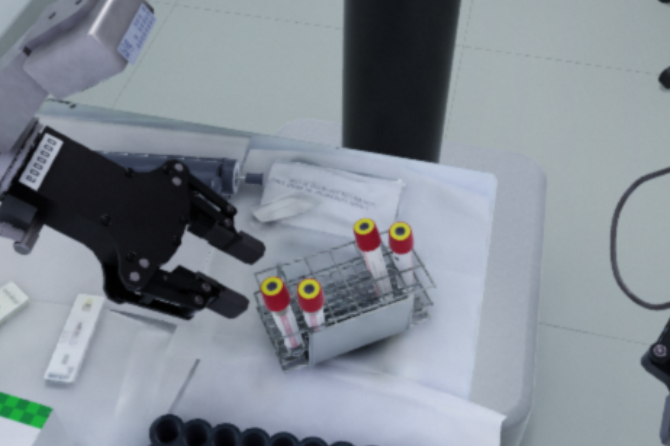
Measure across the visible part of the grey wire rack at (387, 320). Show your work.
Actual size ~ 6.8 cm
Opposite edges: (328, 249), (363, 344)
Apparent size = sqrt((363 - 328)**2 + (344 - 249)**2) = 101 px
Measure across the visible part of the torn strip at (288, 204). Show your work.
Actual size ~ 5.1 cm
Opposite edges: (253, 214), (315, 197)
Apparent size = sqrt((315 - 253)**2 + (214 - 197)**2) = 64 px
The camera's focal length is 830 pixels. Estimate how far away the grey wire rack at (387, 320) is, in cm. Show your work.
Depth = focal length * actual size / apparent size = 830 * 6.8 / 101 = 55.9 cm
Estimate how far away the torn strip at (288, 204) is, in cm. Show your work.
Depth = focal length * actual size / apparent size = 830 * 5.1 / 64 = 66.1 cm
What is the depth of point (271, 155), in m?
0.694
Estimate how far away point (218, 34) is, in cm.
207.2
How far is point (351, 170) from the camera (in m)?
0.683
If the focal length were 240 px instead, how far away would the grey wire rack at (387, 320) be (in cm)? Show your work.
Depth = focal length * actual size / apparent size = 240 * 6.8 / 101 = 16.2 cm
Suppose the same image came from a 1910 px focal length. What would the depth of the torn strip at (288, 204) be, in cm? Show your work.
Depth = focal length * actual size / apparent size = 1910 * 5.1 / 64 = 152.2 cm
